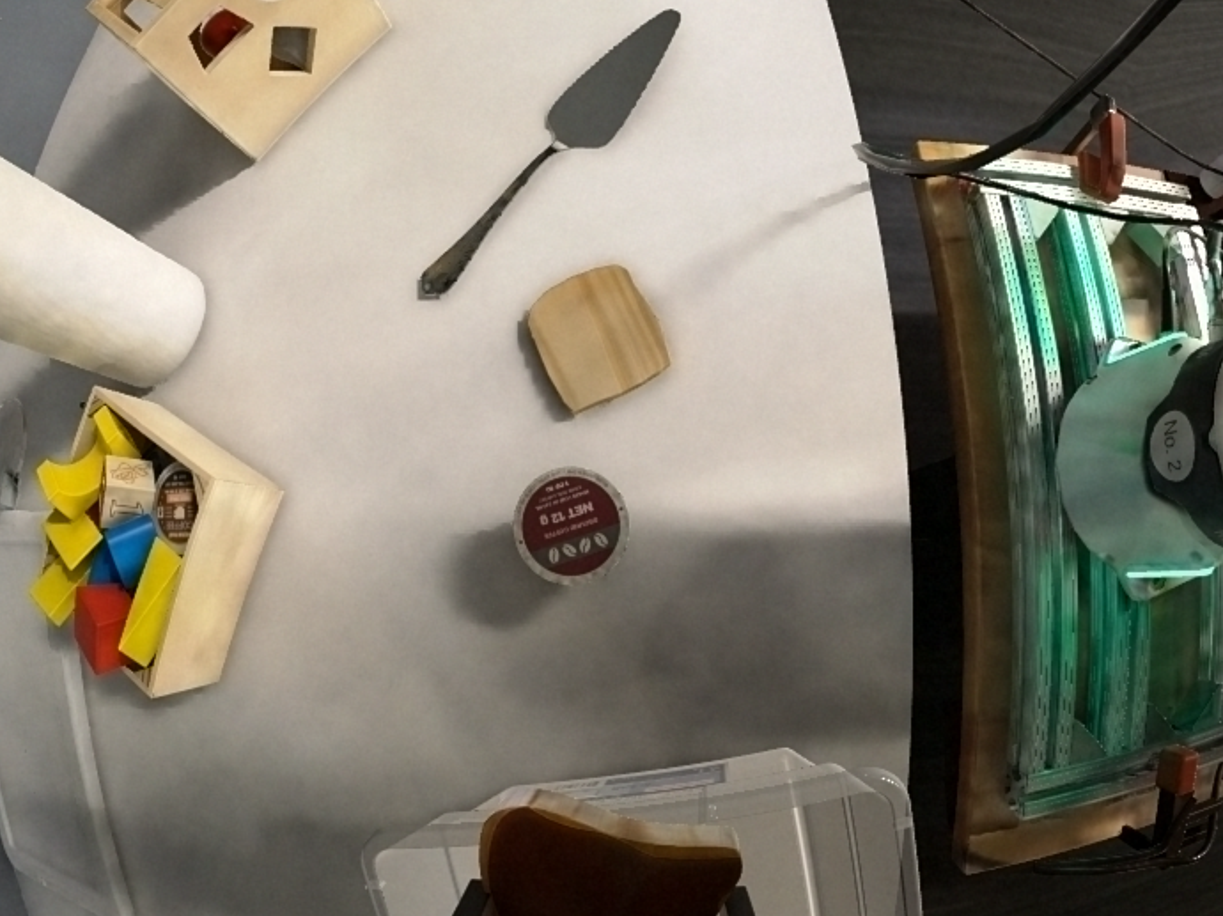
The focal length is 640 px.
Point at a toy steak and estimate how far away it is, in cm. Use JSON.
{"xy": [548, 876], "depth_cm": 13.4}
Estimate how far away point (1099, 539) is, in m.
0.338
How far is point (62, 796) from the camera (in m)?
0.301
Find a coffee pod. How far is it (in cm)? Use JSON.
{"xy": [568, 511], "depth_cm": 26.5}
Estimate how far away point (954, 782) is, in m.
0.440
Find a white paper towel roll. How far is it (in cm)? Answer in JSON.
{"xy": [142, 310], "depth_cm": 28.9}
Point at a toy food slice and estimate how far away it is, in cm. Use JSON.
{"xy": [601, 333], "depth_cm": 31.3}
